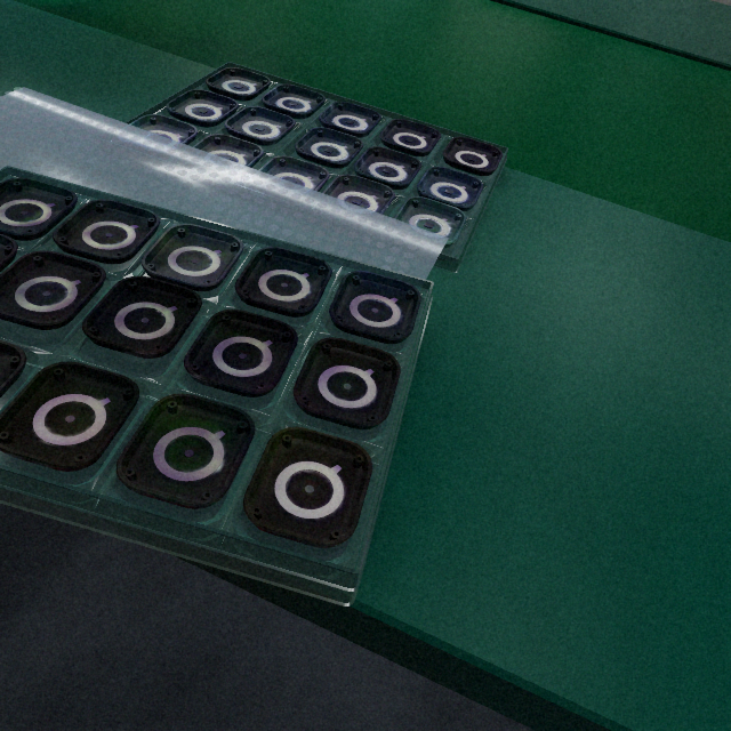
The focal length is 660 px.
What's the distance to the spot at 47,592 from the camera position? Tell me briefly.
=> Close to 922 millimetres.
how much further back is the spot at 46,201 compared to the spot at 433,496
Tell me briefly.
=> Approximately 69 millimetres.
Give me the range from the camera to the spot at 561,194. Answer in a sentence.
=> I'd estimate 448 millimetres.
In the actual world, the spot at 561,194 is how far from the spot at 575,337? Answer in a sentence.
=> It comes to 155 millimetres.
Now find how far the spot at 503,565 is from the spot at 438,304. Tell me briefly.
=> About 145 millimetres.
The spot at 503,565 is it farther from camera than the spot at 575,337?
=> no
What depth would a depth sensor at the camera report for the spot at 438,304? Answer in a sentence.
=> I'd say 336 millimetres.
